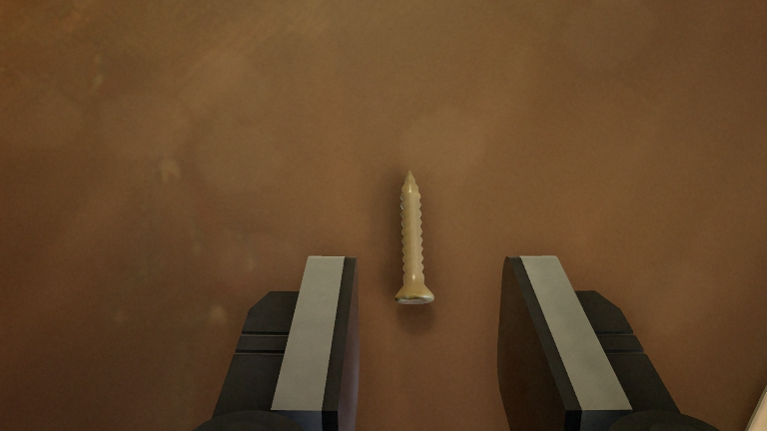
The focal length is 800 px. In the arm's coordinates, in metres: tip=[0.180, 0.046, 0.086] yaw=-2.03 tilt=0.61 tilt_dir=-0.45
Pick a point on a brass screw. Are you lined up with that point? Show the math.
Brass screw: pixel (415, 283)
Where the gripper would land if lowered vertically: (421, 347)
Gap right in the image ≈ -0.001 m
Gap up in the image ≈ 0.012 m
Image right, in the arm's axes = (cos(yaw), sin(yaw)) = (cos(-2.03), sin(-2.03)) = (-0.443, -0.896)
Image up, in the arm's axes = (-sin(yaw), cos(yaw)) = (0.896, -0.443)
Move = gap right * image right + gap up * image up = -0.001 * (-0.443, -0.896) + 0.012 * (0.896, -0.443) = (0.011, -0.004) m
New position = tip + move = (0.180, 0.046) + (0.011, -0.004) = (0.191, 0.042) m
Length of the move = sqrt(0.011^2 + (-0.004)^2) = 0.012 m
Lined up (within 0.02 m)? 0.012 < 0.02, so yes
